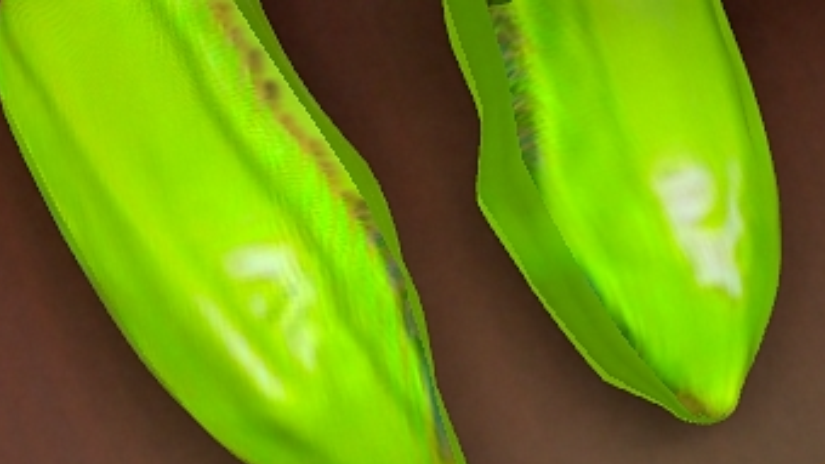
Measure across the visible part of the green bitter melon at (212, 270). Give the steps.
Real span ~ 5.4 cm
Opposite edges: (119, 327), (373, 174)
Apparent span = sqrt((373 - 119)**2 + (327 - 174)**2) = 297 px
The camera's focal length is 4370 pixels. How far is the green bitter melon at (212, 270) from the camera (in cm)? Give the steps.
Distance from the camera = focal length * real span / apparent span = 4370 * 5.4 / 297 = 79.5 cm
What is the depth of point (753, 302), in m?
0.777
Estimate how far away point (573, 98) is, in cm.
77.6
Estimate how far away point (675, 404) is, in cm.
78.1
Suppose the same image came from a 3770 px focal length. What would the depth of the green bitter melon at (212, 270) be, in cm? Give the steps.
Distance from the camera = focal length * real span / apparent span = 3770 * 5.4 / 297 = 68.5 cm
